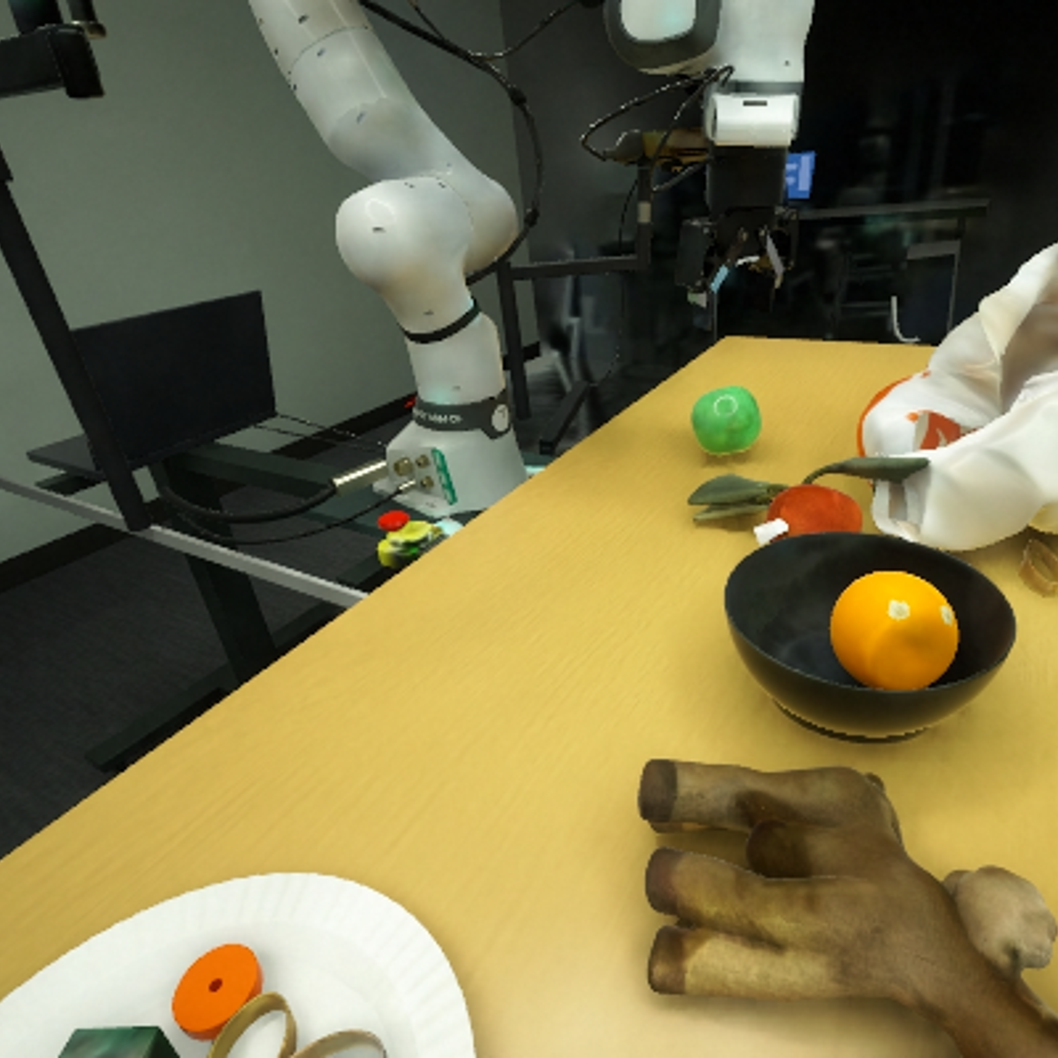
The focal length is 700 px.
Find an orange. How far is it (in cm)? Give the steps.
Position in the image: (916, 641)
Edges: (831, 630), (957, 630)
Size in pixels = 957 − 831 = 126 px
True size ≈ 7.3 cm
Distance = focal length × true size ÷ size in pixels = 700 × 7.3 ÷ 126 = 40.6 cm
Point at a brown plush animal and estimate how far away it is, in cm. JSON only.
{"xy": [815, 834], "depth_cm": 31.3}
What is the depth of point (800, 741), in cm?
42.3
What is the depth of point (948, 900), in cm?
27.9
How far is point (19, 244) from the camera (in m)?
0.806
